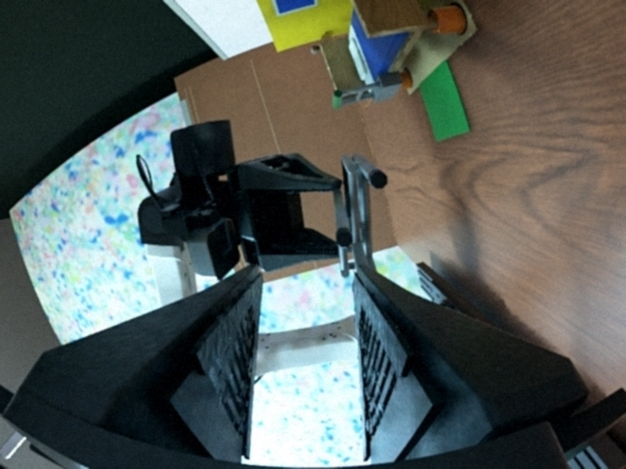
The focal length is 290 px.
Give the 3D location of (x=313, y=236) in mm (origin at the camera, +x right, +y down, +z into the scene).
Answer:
(0, 2, 278)

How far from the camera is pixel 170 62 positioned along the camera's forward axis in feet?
3.294

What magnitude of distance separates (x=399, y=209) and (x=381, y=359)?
78.2cm

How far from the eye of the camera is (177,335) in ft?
0.132

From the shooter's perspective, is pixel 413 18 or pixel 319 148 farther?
pixel 319 148

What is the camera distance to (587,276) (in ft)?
0.484

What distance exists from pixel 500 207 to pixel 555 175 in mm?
105

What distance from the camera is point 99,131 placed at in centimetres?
130.6

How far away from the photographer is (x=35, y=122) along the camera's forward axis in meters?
0.825

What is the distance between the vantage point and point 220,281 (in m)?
0.073

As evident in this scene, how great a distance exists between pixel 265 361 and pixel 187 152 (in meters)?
0.307

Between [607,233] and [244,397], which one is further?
[607,233]

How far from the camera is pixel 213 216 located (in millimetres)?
217

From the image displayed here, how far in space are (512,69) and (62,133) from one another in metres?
1.810

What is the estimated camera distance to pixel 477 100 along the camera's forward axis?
0.241m

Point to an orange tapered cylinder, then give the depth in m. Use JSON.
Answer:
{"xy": [457, 23], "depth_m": 0.195}

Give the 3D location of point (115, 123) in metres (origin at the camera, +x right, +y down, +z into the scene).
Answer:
(-1.156, -0.651, 1.329)

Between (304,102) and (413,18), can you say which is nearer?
(413,18)
